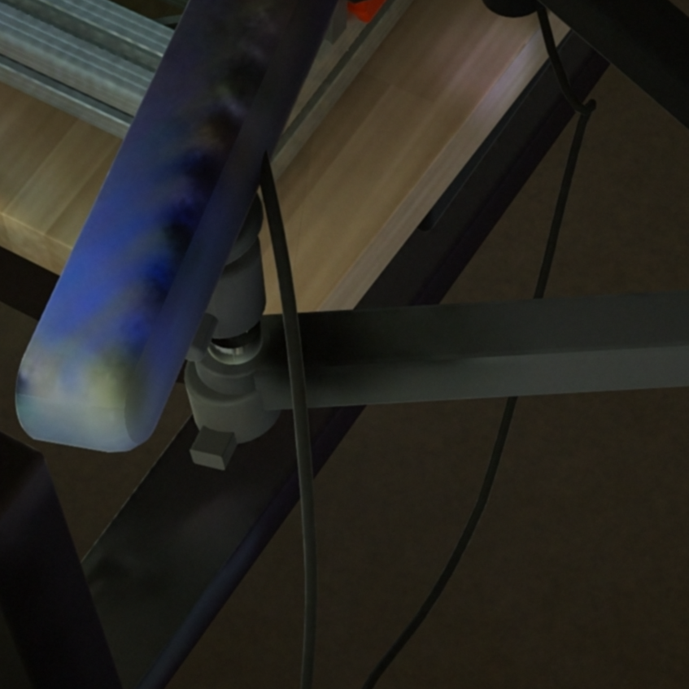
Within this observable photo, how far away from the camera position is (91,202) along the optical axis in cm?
119.5

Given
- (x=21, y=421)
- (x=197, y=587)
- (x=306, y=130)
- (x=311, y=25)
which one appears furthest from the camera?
(x=197, y=587)

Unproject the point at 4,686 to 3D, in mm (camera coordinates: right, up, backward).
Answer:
(-200, -201, -1716)

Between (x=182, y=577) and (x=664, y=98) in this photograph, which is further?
(x=182, y=577)

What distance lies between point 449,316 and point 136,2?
1.361 feet

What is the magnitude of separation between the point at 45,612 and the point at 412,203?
53.5cm

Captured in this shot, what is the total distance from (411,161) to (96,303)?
43.7cm

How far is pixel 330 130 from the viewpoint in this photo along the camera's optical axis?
3.958 ft

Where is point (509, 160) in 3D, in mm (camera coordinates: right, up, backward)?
(119, 132, -2104)

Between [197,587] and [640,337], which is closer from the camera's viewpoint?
[640,337]

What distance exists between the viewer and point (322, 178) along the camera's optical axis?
1193 mm

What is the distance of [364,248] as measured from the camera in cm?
117.3

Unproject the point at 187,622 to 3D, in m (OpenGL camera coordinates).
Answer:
(-0.103, -0.183, -1.925)

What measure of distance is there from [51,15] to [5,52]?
25 mm

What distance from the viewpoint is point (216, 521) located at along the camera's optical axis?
1.959m

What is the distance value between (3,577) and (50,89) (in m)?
0.439

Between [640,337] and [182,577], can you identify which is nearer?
[640,337]

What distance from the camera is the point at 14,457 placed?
1.558 m

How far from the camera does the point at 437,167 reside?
120.0 cm

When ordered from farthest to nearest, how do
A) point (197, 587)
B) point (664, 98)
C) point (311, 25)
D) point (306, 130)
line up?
point (197, 587) → point (306, 130) → point (664, 98) → point (311, 25)

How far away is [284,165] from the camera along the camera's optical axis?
1193 millimetres

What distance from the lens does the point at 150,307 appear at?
0.770 meters

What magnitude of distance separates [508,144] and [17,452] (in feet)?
2.155
